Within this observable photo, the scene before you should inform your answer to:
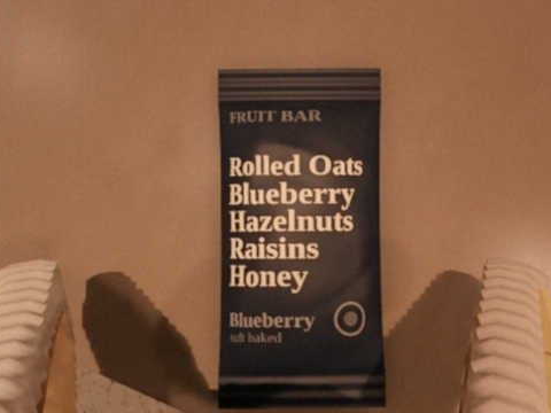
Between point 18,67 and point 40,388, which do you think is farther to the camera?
point 18,67

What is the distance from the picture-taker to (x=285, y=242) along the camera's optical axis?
0.548 ft

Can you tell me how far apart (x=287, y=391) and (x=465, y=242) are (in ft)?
0.29

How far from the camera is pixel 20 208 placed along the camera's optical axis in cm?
18.9

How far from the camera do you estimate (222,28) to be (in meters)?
0.19

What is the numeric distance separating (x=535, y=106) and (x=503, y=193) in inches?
1.44

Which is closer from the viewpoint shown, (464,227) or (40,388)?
(40,388)

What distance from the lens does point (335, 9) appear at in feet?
0.61

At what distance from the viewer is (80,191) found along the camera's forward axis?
18.8 centimetres

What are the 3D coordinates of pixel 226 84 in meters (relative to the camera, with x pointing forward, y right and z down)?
(0.181, -0.018, -0.046)

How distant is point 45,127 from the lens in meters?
0.19

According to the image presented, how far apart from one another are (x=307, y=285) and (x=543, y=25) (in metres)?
0.14

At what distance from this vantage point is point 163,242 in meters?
0.18

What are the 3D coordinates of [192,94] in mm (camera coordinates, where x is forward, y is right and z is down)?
(187, -32, -44)

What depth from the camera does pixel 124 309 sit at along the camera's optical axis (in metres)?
0.18

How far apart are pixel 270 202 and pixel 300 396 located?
72 millimetres
